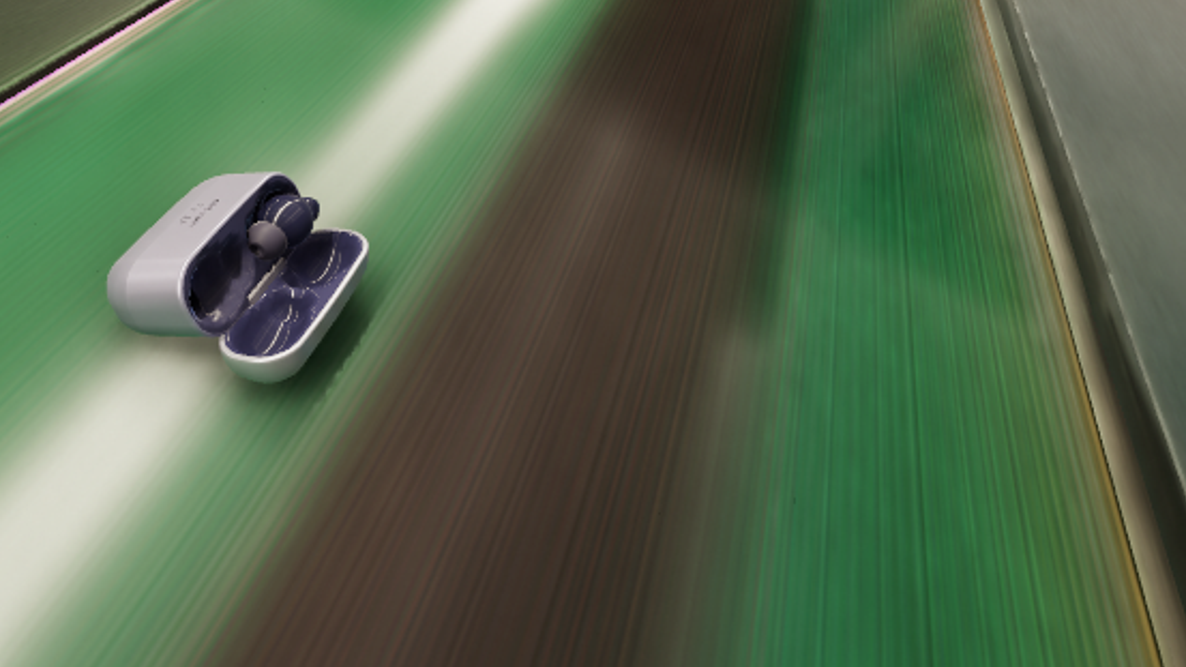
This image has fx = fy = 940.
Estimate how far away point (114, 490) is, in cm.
21.8
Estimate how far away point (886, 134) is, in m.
0.50
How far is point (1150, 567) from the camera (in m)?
0.32
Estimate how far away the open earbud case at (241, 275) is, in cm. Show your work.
Physical span ≈ 5.4 cm
Edges: (160, 218), (323, 334)
Span in pixels = √((323 - 160)² + (334 - 218)²) = 200 px
Distance from the camera = focal length × physical span / span in pixels = 940 × 5.4 / 200 = 25.4 cm
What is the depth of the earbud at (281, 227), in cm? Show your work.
Physical span ≈ 2.0 cm
Edges: (264, 259), (298, 197)
Span in pixels = √((298 - 264)² + (259 - 197)²) = 71 px
Distance from the camera = focal length × physical span / span in pixels = 940 × 2.0 / 71 = 26.5 cm
